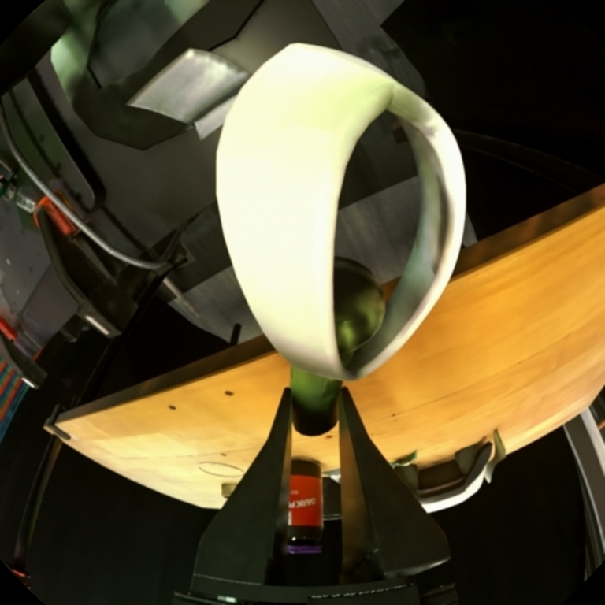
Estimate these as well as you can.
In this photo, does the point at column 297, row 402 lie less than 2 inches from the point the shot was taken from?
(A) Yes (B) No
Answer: B
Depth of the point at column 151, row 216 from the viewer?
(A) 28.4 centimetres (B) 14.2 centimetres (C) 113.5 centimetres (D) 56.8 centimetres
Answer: B
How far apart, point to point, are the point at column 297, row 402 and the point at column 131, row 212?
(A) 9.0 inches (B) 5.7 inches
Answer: B
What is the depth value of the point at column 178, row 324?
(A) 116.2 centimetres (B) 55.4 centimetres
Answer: A
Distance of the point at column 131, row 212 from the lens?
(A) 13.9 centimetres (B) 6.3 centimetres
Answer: A
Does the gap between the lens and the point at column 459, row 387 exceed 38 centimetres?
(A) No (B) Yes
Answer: A
